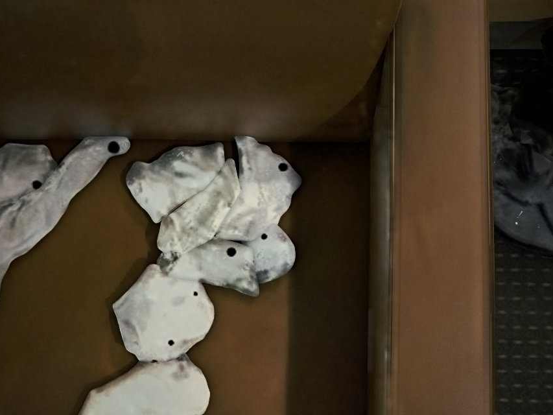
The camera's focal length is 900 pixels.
What is the depth separation between pixel (x=66, y=37) and pixel (x=539, y=331), the farther of the two (centimeters)? Just the number.
Answer: 57.4
What is the depth separation between pixel (x=460, y=96) and pixel (x=163, y=314), the farther of the two (centimeters)? Just the number.
Answer: 17.1
Is pixel (x=378, y=351) nearer than 40 cm to the camera or not? Reply YES or NO.
Answer: NO
